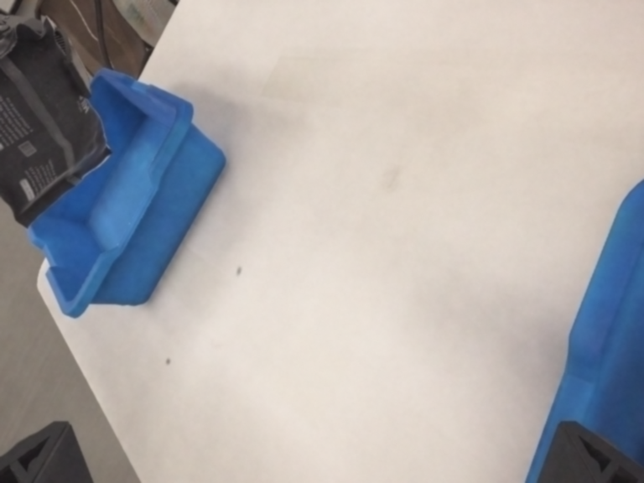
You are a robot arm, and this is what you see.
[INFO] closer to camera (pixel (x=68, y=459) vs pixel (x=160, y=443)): pixel (x=68, y=459)
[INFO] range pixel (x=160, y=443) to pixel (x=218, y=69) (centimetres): 44
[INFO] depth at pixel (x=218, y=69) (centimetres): 58
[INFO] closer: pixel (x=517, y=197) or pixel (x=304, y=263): pixel (x=517, y=197)
